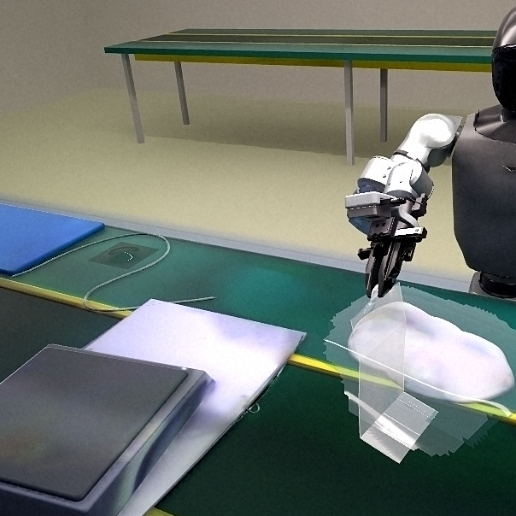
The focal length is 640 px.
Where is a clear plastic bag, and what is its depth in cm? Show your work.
Position in the image: (387, 325)
Opposite edges: (375, 286), (389, 456)
Span in pixels = √((389 - 375)² + (456 - 286)²) = 171 px
Actual span ≈ 23.3 cm
Depth = focal length × actual span / span in pixels = 640 × 23.3 / 171 = 87.2 cm
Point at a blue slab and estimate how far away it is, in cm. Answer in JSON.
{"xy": [31, 242], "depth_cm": 151.0}
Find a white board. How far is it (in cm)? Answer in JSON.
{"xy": [235, 340], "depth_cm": 110.6}
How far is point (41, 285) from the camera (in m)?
1.344
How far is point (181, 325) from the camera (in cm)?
115.9
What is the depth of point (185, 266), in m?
1.388
